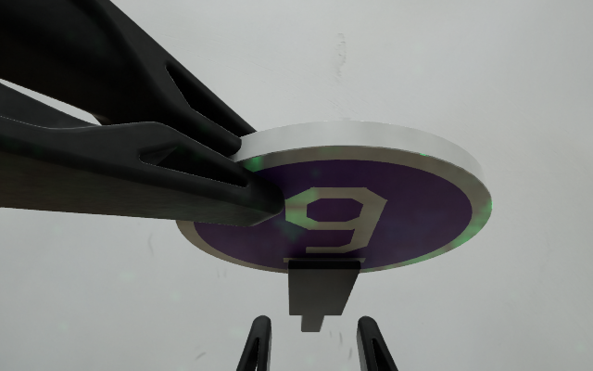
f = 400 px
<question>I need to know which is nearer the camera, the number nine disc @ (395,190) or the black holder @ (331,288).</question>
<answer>the number nine disc</answer>
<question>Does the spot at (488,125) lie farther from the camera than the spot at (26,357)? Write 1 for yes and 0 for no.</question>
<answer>1</answer>
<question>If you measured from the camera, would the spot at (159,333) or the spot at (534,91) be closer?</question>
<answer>the spot at (159,333)</answer>
